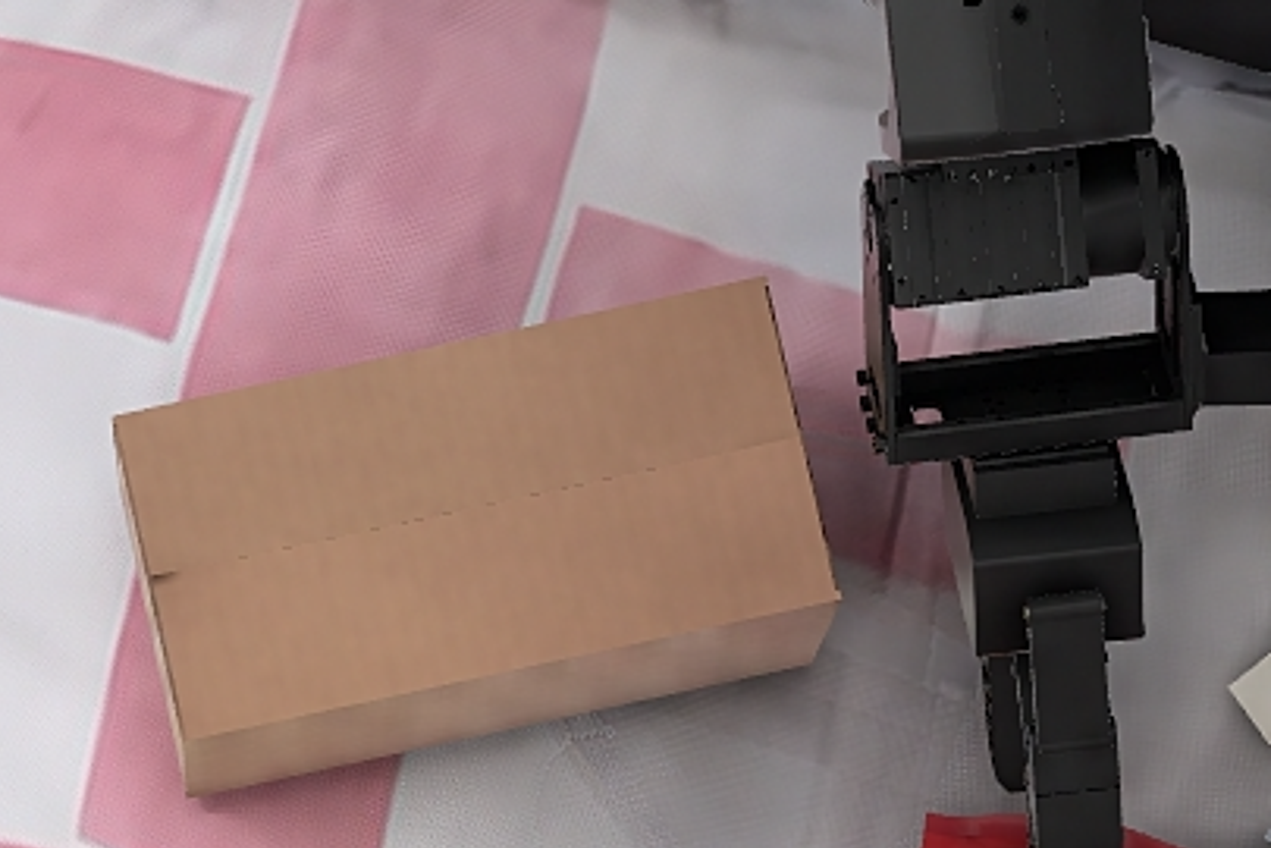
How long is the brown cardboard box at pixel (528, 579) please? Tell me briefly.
0.21 meters.
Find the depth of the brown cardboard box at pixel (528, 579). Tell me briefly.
2.39 meters or so.
